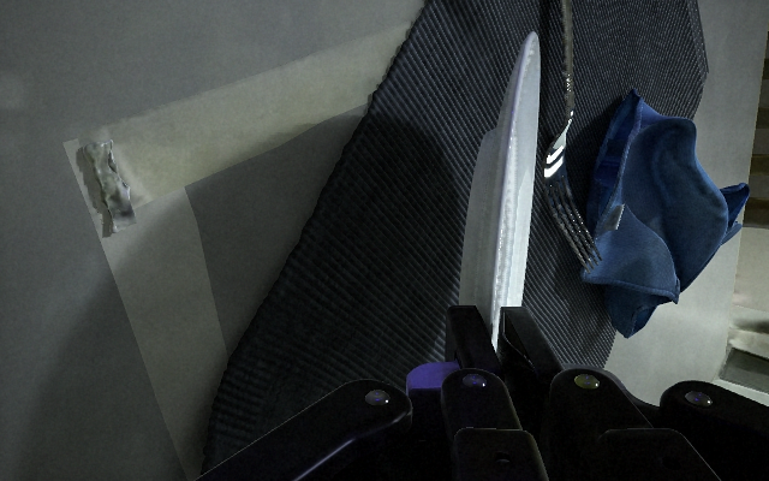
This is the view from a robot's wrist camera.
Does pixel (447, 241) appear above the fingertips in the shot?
Yes
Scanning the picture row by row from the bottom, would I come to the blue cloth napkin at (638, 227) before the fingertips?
No
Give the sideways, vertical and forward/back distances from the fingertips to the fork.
Right: 7.0 cm, up: 1.2 cm, forward: 18.7 cm
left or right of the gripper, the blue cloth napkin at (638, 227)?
Right
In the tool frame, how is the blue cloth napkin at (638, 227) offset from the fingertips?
Right: 12.5 cm, down: 3.0 cm, forward: 20.5 cm
